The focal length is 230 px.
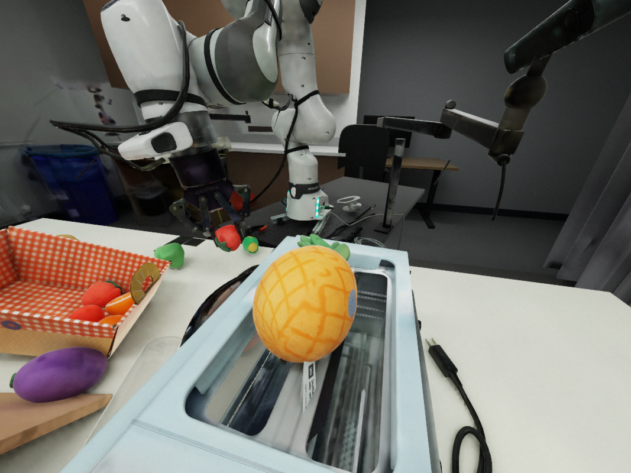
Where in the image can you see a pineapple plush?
(300, 292)

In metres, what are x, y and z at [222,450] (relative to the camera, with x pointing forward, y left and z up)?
(0.121, 0.048, -0.112)

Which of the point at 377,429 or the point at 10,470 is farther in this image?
the point at 10,470

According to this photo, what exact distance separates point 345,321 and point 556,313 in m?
0.610

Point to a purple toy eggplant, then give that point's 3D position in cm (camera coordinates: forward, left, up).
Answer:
[49, 370], at (30.4, 33.4, -17.0)

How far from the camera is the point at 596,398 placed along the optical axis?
32.5cm

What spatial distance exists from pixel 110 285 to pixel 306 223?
0.678m

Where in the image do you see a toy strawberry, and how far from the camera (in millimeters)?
[225, 242], 433 millimeters

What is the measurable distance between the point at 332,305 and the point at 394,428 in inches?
3.03

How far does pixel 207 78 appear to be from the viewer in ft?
1.154

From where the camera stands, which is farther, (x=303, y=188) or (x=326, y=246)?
(x=303, y=188)

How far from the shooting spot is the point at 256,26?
1.080ft

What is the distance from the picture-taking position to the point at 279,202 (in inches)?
50.72

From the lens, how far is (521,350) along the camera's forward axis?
39.7 cm

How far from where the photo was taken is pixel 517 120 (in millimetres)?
259

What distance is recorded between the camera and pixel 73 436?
0.983 feet

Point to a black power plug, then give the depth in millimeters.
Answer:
[451, 371], 349 millimeters

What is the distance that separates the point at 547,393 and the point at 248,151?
7.763 feet

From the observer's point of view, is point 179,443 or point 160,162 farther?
point 160,162

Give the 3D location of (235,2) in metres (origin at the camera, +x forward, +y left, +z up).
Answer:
(0.432, 0.146, 0.434)

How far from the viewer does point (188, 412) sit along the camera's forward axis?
0.156 meters
